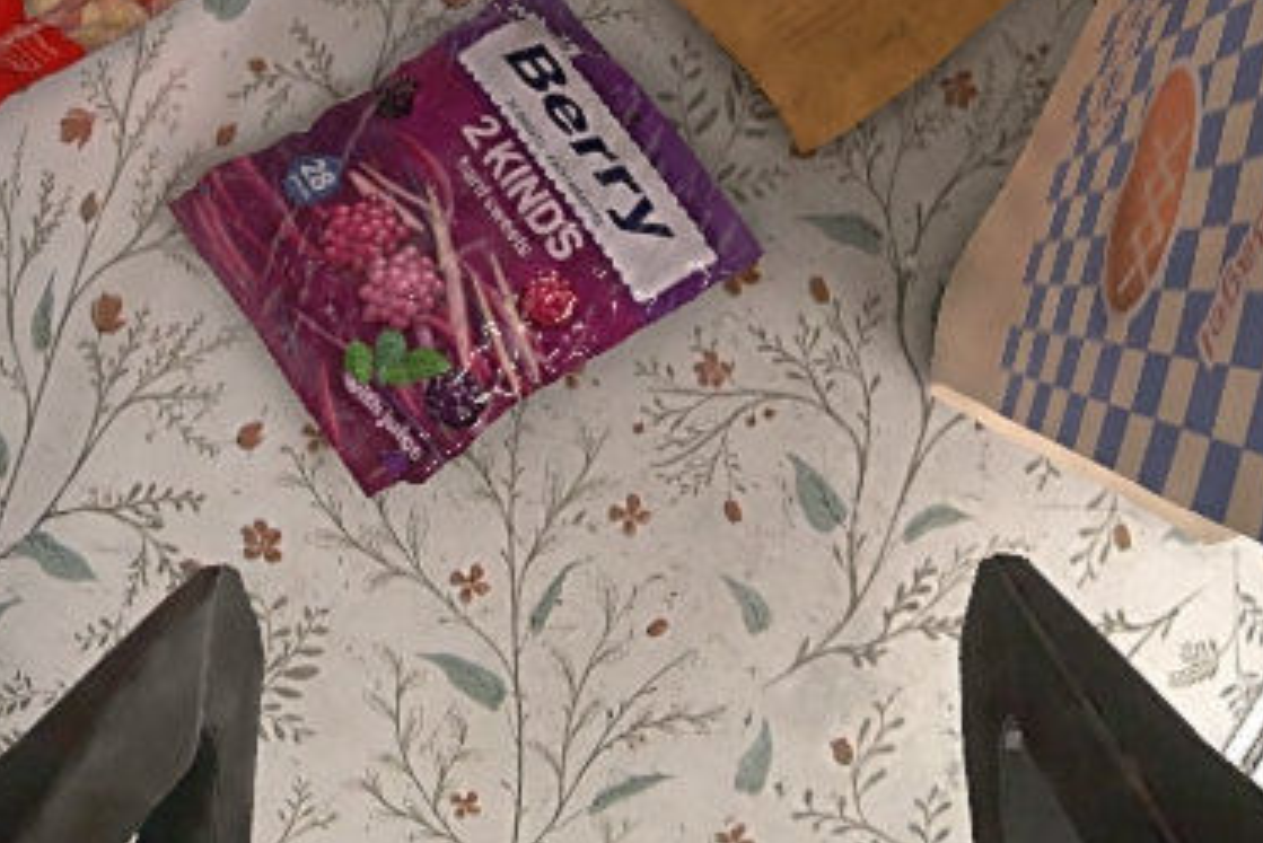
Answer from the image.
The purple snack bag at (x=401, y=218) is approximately 155 millimeters in width.
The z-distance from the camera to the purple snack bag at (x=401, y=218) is 333 millimeters.
